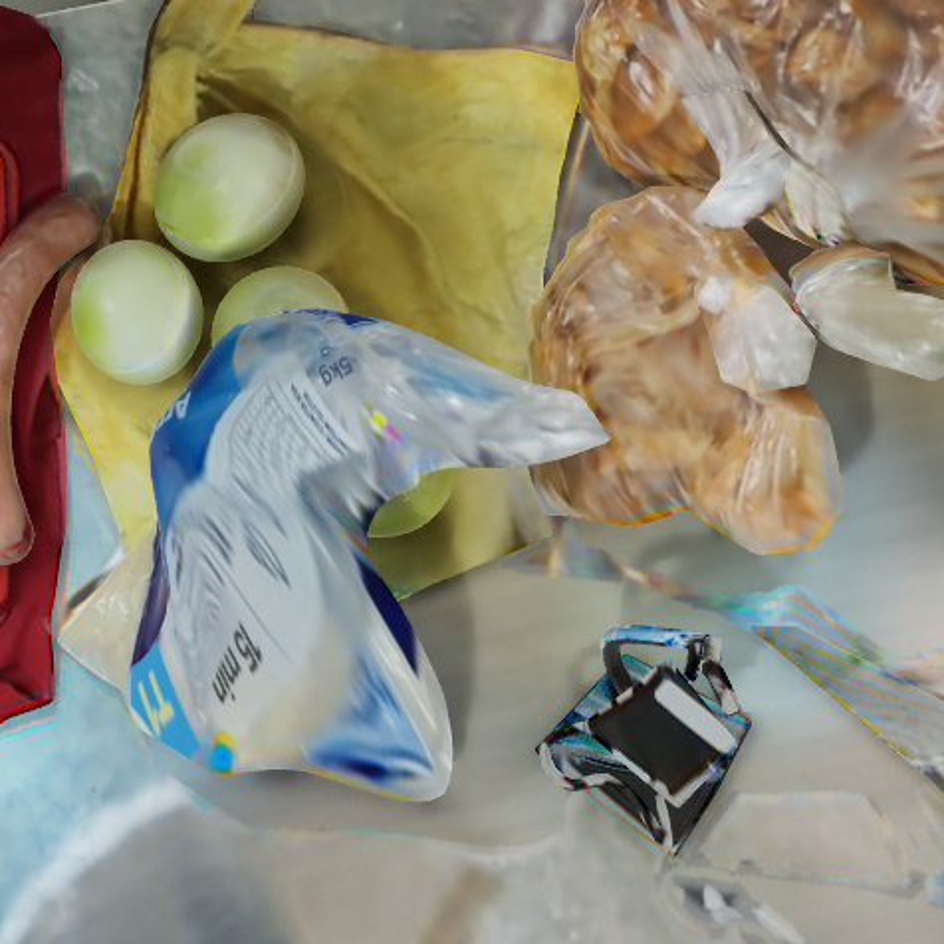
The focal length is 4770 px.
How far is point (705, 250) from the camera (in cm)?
245.3
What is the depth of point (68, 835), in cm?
251.2
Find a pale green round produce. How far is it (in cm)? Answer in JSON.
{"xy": [131, 342], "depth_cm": 247.3}
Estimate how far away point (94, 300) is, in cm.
247.7
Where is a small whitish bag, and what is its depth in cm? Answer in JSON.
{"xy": [869, 308], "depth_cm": 240.3}
